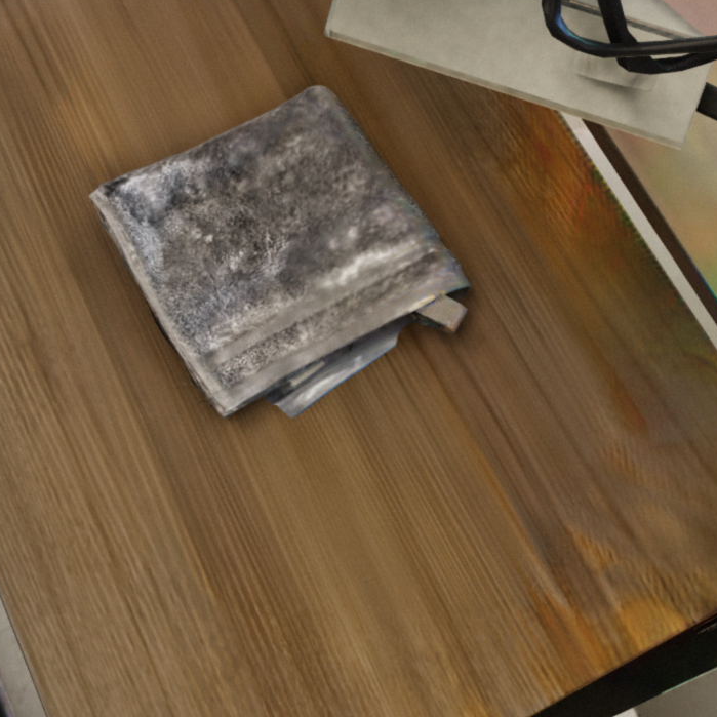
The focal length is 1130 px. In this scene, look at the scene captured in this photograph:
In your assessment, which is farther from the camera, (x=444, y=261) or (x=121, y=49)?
(x=121, y=49)

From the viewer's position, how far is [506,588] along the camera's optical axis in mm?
647

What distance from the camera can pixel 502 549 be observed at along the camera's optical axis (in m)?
0.655

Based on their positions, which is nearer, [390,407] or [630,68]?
[630,68]

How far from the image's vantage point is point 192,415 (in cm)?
67.6

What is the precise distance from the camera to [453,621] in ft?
2.099

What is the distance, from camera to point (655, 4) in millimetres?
382

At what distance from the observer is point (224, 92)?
2.483ft

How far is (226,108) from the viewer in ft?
2.469

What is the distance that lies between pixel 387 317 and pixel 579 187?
0.170 meters

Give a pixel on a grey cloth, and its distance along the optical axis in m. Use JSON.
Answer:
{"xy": [305, 245], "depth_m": 0.693}

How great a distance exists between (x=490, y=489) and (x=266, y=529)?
0.134m

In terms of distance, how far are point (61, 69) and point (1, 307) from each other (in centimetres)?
17.6

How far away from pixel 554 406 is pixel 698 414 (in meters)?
0.089

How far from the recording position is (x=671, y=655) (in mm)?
732

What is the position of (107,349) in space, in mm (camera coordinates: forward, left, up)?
(688, 152, 6)

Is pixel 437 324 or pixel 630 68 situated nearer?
pixel 630 68

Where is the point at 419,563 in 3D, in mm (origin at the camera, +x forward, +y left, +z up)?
(650, -35, -118)
